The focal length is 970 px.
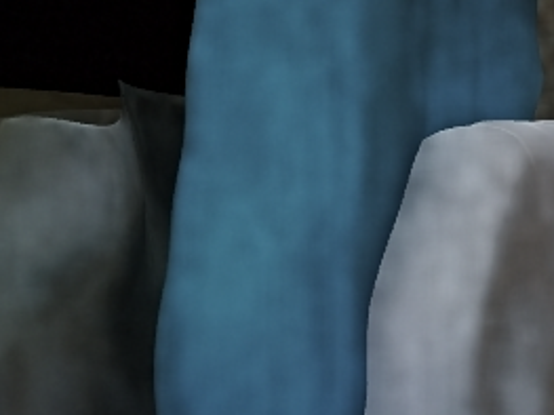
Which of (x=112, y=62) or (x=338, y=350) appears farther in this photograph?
(x=112, y=62)

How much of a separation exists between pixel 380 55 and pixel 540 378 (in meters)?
0.055

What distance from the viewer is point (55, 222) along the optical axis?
14.1 centimetres

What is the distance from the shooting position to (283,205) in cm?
13.1

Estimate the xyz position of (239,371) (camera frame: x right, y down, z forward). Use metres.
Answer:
(-0.005, 0.022, 0.130)

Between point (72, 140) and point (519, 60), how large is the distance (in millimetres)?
138

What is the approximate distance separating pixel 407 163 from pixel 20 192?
0.058 meters

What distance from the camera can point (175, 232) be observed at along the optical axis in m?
0.138

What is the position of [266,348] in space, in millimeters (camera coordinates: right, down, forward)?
(-1, 19, 129)

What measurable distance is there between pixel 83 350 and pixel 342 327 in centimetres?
4.5

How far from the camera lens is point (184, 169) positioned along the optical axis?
0.459 feet

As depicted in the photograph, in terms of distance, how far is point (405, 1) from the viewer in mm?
150

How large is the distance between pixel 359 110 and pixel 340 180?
0.011 metres

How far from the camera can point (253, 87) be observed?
0.136 m

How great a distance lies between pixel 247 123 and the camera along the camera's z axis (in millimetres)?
135

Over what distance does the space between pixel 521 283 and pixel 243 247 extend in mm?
49

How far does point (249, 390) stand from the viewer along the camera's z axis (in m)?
0.129

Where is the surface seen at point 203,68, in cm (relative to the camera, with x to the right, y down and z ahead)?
(-1.1, -2.0, 14.0)

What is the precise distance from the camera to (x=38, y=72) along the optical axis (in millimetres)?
201
